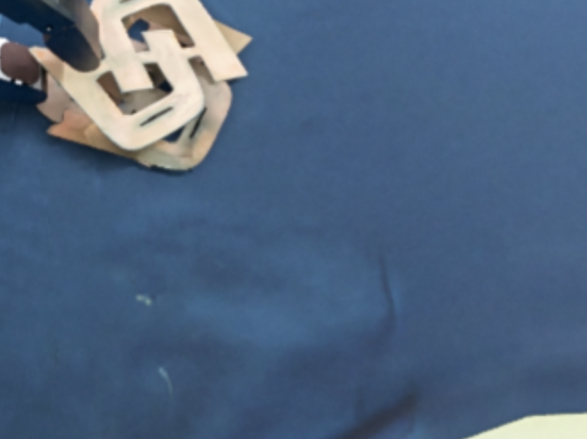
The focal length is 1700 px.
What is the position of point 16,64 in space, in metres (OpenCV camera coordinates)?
(-0.190, -0.107, 1.158)

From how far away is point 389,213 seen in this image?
3.858 feet

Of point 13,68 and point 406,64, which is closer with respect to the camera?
point 13,68

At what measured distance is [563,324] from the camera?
1.146 meters

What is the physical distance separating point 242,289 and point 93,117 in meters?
0.159

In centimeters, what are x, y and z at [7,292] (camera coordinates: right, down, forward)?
(-18.9, 4.9, 111.3)

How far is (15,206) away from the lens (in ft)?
3.759

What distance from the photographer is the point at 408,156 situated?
47.24 inches

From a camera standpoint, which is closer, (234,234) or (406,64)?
(234,234)

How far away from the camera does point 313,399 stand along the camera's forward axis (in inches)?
43.33

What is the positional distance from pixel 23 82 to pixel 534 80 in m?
0.368

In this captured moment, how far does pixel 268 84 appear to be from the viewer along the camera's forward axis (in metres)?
1.217

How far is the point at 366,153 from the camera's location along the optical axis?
119.7 centimetres

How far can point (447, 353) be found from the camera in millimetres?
1126

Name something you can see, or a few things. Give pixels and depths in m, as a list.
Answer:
- pale interlocked cutout [222,59]: 1.213 m

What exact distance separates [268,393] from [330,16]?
0.306m

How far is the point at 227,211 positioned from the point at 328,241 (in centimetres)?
7.2
